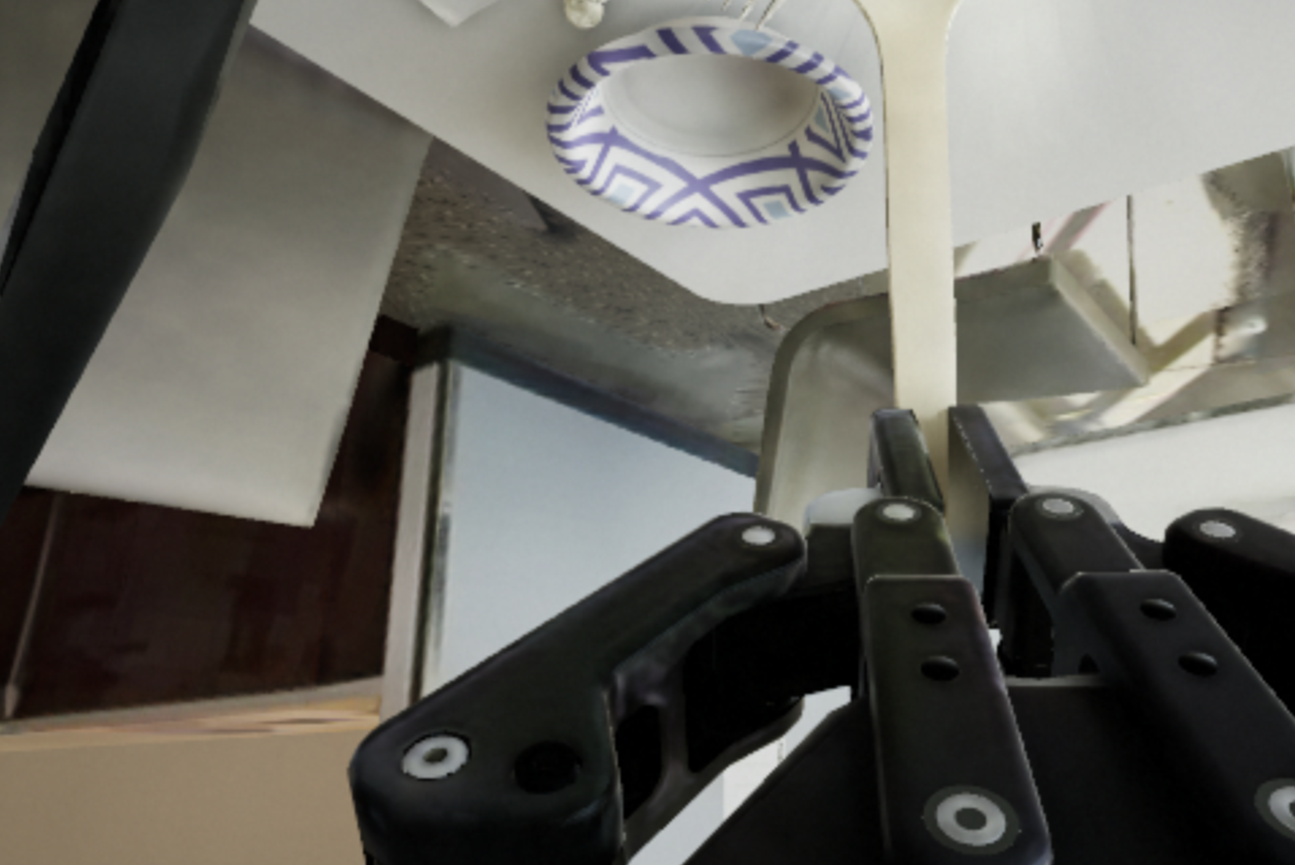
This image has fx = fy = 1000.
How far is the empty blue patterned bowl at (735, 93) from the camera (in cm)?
44.2
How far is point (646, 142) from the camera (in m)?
0.503
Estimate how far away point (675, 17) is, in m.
0.430
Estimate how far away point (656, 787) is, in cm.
10.9
